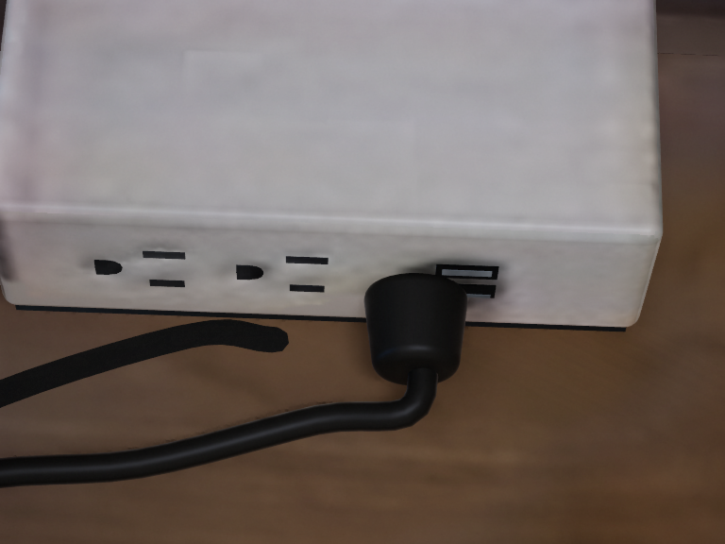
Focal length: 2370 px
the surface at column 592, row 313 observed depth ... 20.2 inches
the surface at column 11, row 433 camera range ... 20.2 inches
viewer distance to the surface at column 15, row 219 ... 19.1 inches
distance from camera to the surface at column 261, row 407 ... 20.3 inches
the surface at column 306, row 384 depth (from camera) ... 20.4 inches
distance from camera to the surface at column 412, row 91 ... 19.6 inches
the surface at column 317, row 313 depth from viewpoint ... 20.4 inches
